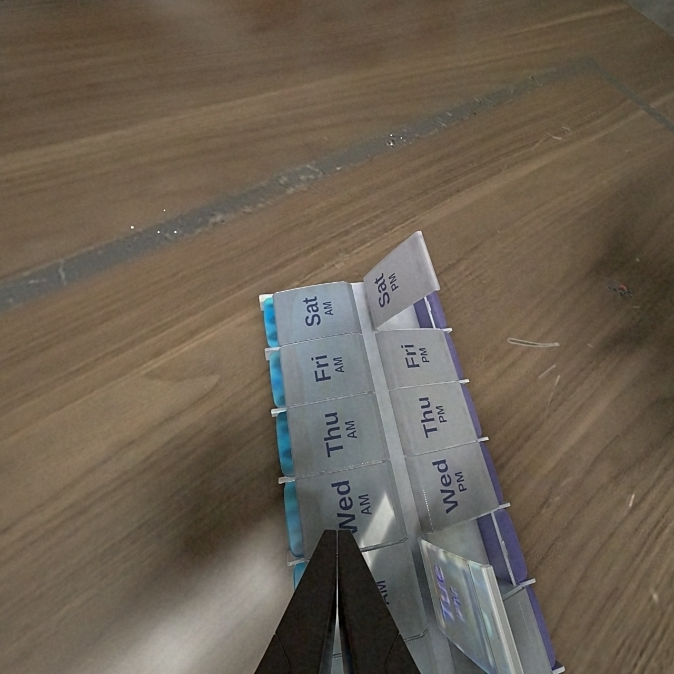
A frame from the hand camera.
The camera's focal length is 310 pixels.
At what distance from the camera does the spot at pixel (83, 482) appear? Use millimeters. 144 mm
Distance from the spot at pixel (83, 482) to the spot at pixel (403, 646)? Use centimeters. 15.4 cm
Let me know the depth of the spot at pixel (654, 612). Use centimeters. 16.3 cm
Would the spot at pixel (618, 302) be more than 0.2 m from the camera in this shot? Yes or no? yes
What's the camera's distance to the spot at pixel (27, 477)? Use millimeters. 141 mm
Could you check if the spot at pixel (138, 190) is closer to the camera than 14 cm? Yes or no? no
